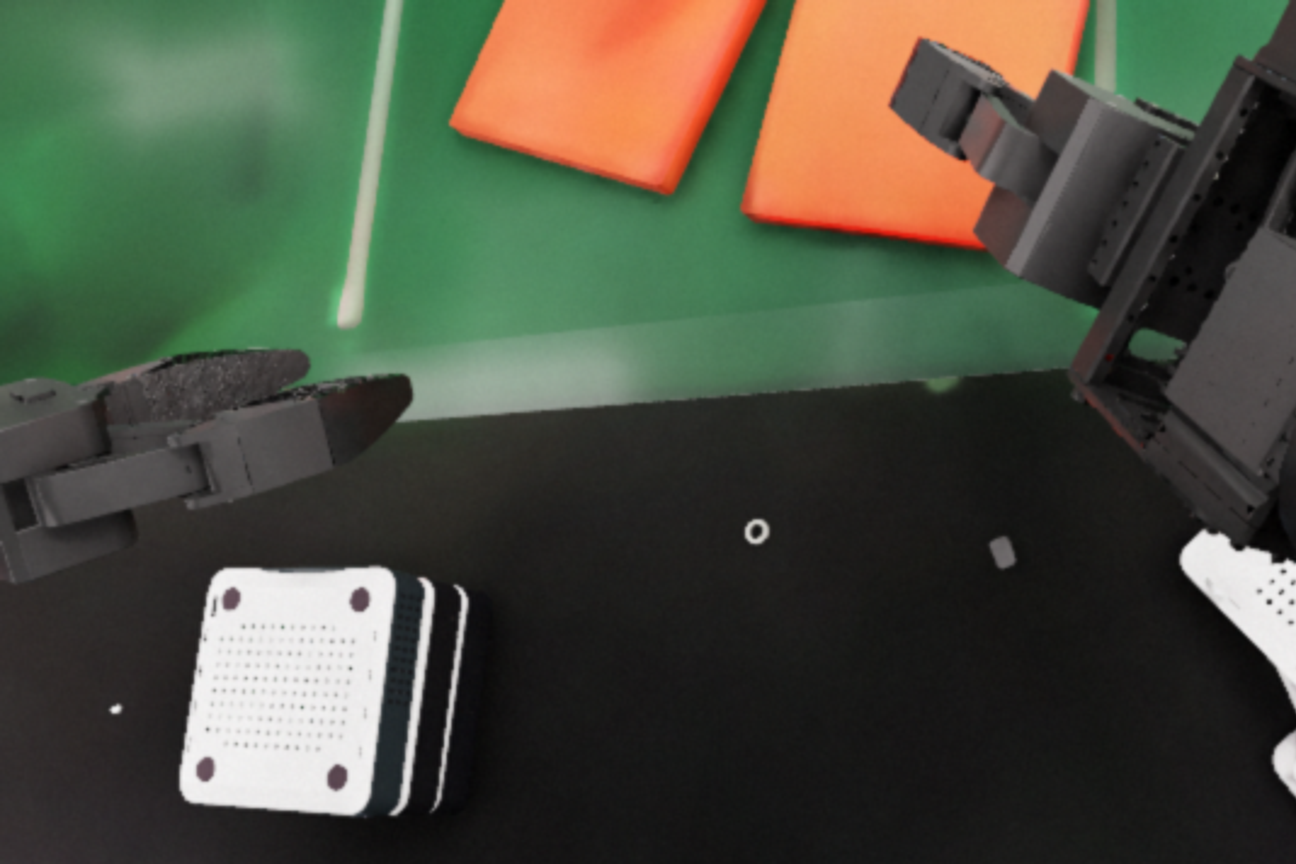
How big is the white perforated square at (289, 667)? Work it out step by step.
True span: about 9.9 cm
Edge pixels: (272, 808), (301, 573)
Span in the image = sqrt((301 - 272)^2 + (808 - 573)^2) = 237 px
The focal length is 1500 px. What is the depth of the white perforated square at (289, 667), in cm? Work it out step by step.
Depth = focal length * true span / span in the image = 1500 * 9.9 / 237 = 62.7 cm
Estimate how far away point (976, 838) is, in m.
0.580
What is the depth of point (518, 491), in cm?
70.7
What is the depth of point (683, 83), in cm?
71.2
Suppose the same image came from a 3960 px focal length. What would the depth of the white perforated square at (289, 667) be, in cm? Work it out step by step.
Depth = focal length * true span / span in the image = 3960 * 9.9 / 237 = 165.4 cm
